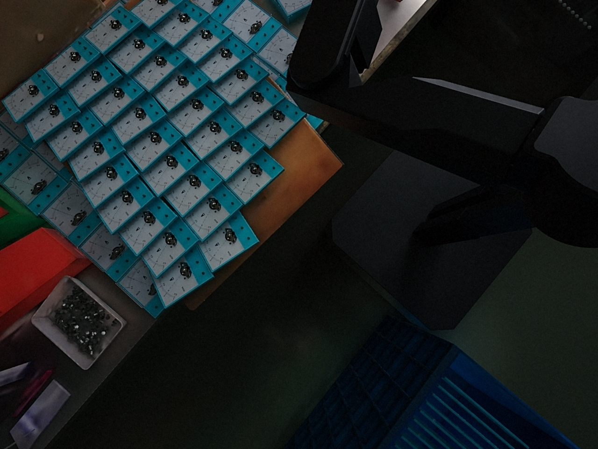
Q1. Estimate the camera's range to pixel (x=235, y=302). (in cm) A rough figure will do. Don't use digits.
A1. one hundred forty-eight centimetres

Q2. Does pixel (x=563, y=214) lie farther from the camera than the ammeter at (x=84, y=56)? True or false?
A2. false

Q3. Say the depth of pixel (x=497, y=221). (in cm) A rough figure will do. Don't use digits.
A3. eighty-one centimetres

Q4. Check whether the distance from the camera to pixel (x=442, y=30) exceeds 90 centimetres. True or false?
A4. true

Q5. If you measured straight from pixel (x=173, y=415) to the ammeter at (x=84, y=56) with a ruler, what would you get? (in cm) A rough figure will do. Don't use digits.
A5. one hundred thirty-four centimetres

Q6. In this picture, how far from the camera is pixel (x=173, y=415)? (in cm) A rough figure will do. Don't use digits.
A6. one hundred forty-one centimetres

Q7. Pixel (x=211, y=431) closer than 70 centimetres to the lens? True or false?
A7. false

